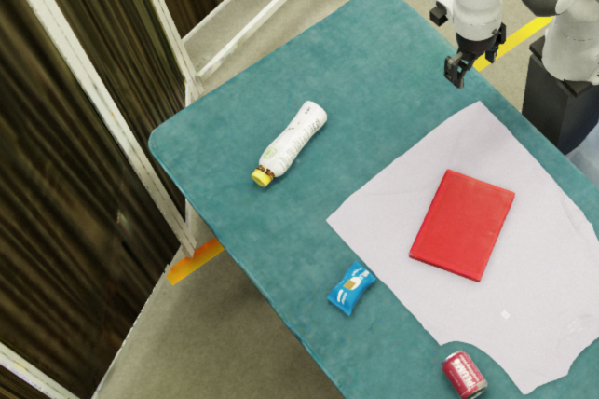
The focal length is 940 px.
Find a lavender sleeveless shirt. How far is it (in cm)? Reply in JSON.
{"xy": [554, 292], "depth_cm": 197.4}
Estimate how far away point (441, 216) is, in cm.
204.4
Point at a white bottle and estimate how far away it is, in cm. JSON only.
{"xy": [304, 124], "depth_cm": 211.1}
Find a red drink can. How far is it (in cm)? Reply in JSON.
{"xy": [460, 368], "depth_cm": 186.0}
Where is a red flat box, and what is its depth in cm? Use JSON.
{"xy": [459, 203], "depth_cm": 205.5}
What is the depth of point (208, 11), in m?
2.850
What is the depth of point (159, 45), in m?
2.655
